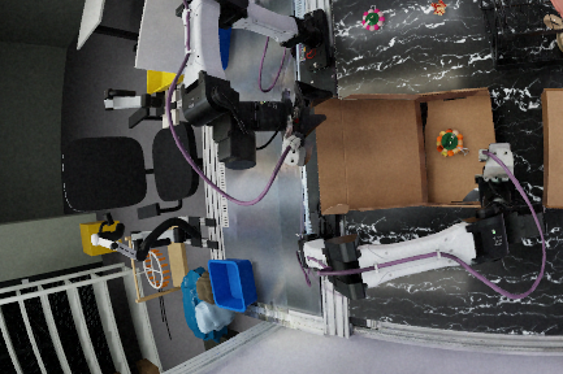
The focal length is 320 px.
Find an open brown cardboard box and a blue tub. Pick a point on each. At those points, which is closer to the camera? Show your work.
Open brown cardboard box: pixel (385, 147), depth: about 71.0 cm
Blue tub: pixel (232, 275), depth: about 117.6 cm
Compare the depths: 71.0 < 117.6
Answer: open brown cardboard box
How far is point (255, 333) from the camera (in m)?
1.017
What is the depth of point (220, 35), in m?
1.048
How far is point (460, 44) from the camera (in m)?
0.692
